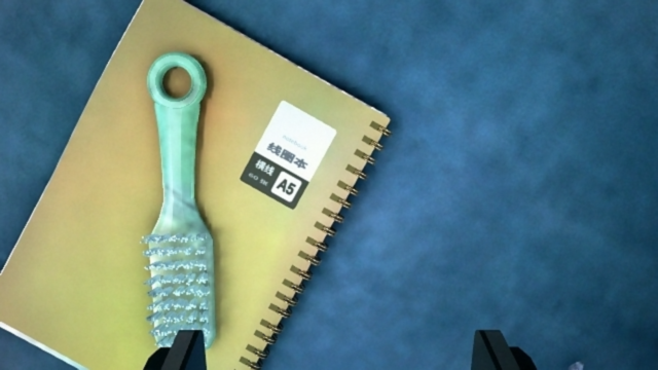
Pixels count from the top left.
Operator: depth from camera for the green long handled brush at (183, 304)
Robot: 0.289 metres
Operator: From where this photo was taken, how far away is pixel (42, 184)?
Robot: 0.309 metres
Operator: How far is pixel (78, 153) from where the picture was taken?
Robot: 0.299 metres
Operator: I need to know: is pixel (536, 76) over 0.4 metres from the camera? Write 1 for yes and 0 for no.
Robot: 0
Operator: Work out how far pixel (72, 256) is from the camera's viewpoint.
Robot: 0.304 metres
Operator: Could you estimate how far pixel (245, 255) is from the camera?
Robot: 0.301 metres
